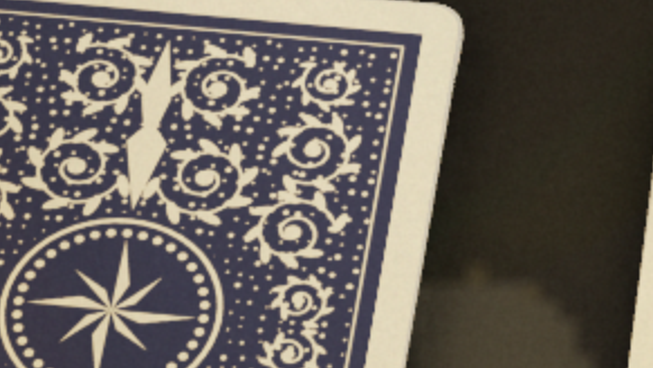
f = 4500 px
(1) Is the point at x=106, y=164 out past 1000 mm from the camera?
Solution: no
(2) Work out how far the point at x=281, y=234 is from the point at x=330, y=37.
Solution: 27 mm
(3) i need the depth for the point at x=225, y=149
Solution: 485 mm
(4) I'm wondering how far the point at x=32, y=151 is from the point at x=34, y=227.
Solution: 10 mm
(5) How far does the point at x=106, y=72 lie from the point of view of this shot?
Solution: 492 mm
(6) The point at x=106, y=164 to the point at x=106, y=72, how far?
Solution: 12 mm
